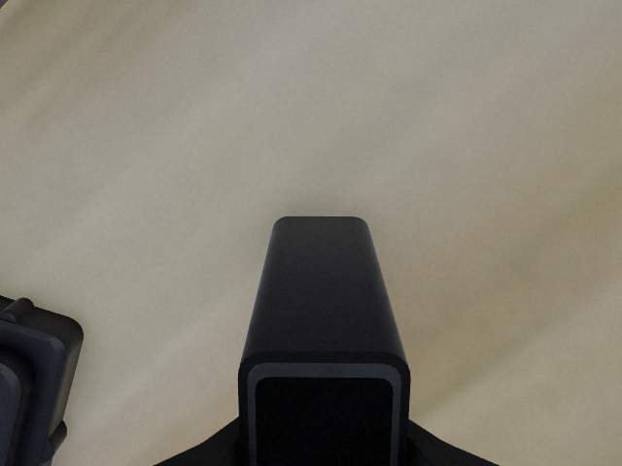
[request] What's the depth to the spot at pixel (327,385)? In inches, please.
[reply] 4.9 inches
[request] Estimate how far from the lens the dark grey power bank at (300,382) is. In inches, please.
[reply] 4.9 inches
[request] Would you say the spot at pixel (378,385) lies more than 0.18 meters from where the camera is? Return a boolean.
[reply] false
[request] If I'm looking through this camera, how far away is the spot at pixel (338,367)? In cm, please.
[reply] 12.3 centimeters
